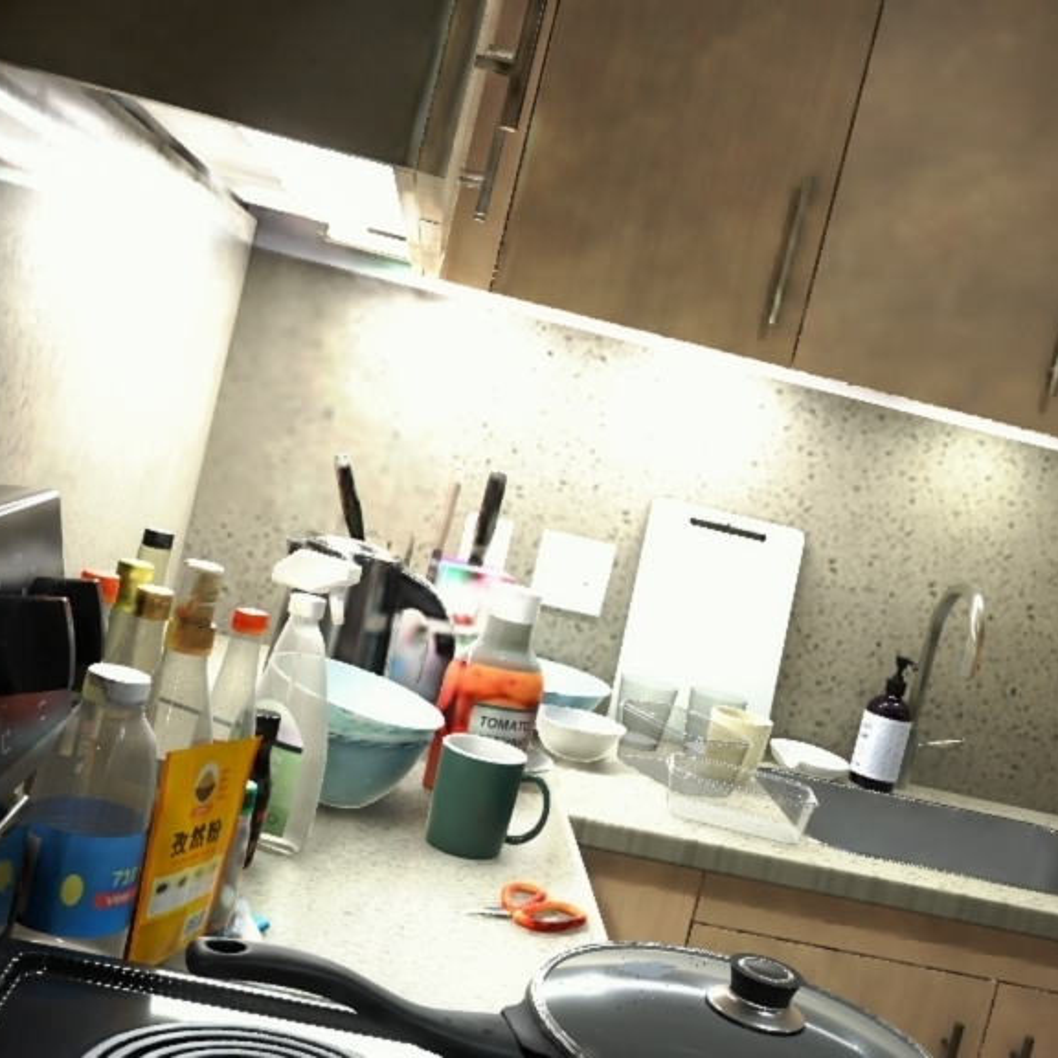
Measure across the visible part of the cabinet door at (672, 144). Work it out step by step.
Physical size ≈ 41.9 cm
Opposite edges: (534, 109), (835, 185)
Size in pixels = √((835 − 534)² + (185 − 109)²) = 310 px
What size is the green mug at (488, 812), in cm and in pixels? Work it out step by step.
Physical size ≈ 12.9 cm
Opposite edges: (479, 859), (502, 742)
Size in pixels = √((502 − 479)² + (859 − 742)²) = 119 px
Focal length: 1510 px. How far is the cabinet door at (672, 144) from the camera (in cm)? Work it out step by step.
Distance from the camera = focal length × physical size / size in pixels = 1510 × 41.9 / 310 = 204.1 cm
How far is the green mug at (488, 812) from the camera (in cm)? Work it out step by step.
Distance from the camera = focal length × physical size / size in pixels = 1510 × 12.9 / 119 = 163.7 cm
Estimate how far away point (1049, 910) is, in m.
1.893
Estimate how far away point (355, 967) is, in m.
1.190
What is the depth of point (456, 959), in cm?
125.6
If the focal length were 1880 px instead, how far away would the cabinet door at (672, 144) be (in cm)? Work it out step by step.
Distance from the camera = focal length × physical size / size in pixels = 1880 × 41.9 / 310 = 254.1 cm
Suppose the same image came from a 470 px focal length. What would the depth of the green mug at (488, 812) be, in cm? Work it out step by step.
Distance from the camera = focal length × physical size / size in pixels = 470 × 12.9 / 119 = 50.9 cm
